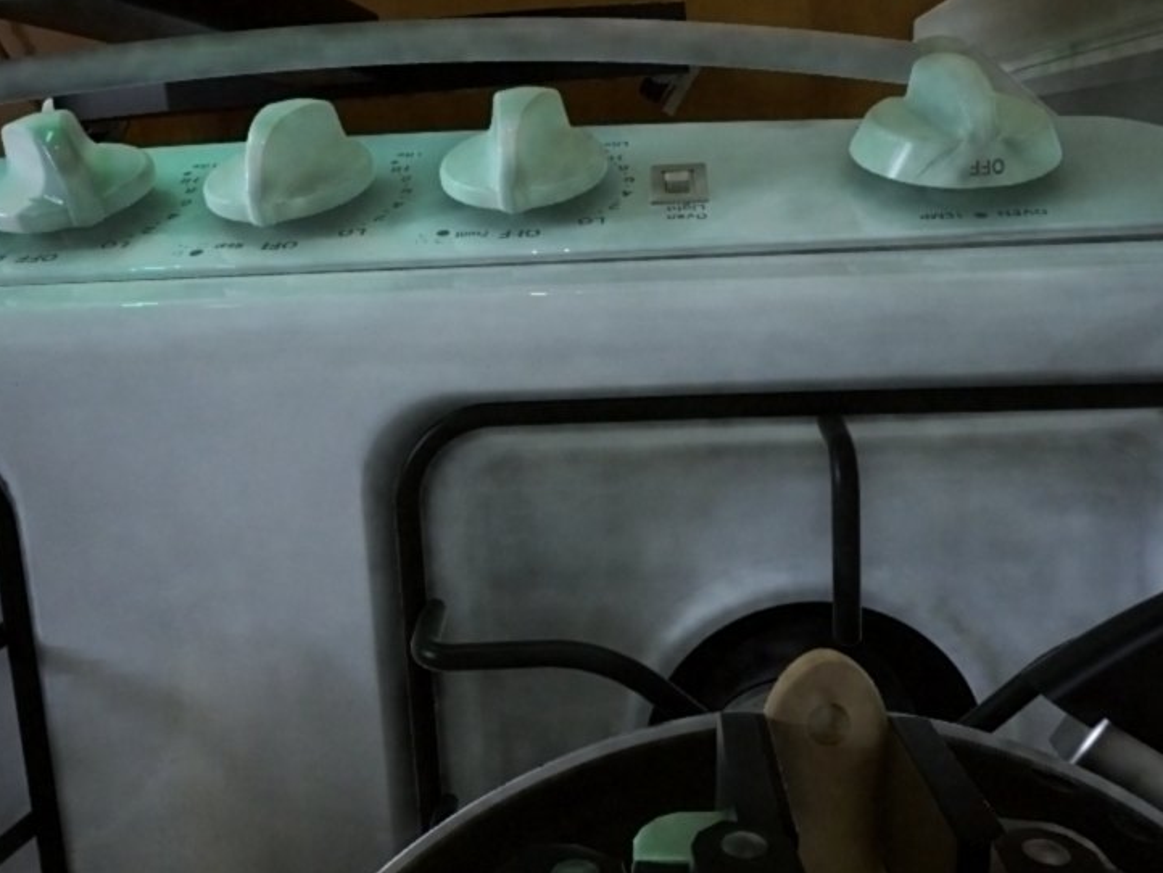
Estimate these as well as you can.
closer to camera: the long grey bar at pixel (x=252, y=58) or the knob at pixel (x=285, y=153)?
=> The knob
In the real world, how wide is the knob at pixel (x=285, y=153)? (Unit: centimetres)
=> 4.8 cm
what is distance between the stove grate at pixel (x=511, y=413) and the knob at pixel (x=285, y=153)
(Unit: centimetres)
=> 10.7 cm
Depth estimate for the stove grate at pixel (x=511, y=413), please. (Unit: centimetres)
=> 27.4 cm
